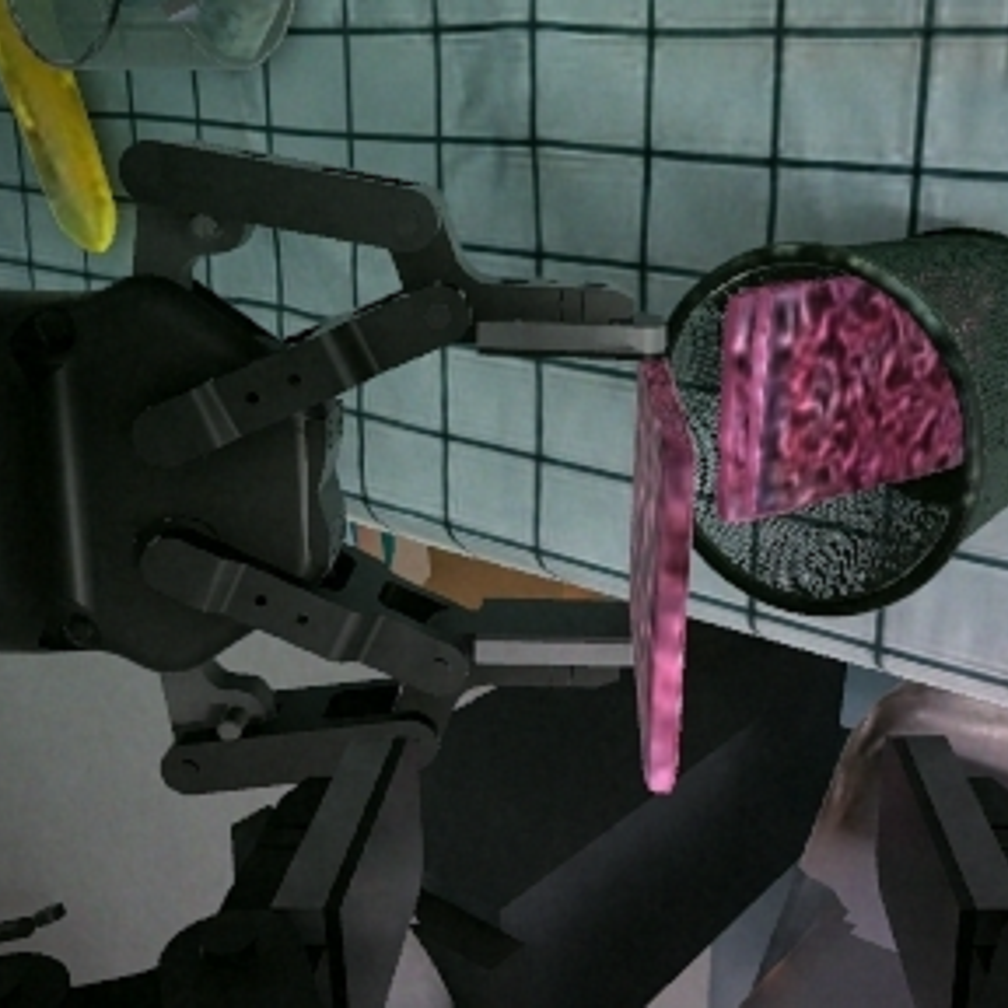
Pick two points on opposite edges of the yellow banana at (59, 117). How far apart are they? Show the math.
True size ~ 2.9 cm
Edge pixels: (21, 132), (83, 108)
Size in pixels = sqrt((83 - 21)**2 + (132 - 108)**2) = 66 px
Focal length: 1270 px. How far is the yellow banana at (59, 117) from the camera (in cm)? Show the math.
Depth = focal length * true size / size in pixels = 1270 * 2.9 / 66 = 55.8 cm
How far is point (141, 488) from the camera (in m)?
0.255
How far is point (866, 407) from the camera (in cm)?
33.9
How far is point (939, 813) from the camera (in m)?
0.134
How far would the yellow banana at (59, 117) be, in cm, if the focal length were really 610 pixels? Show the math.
Depth = focal length * true size / size in pixels = 610 * 2.9 / 66 = 26.8 cm
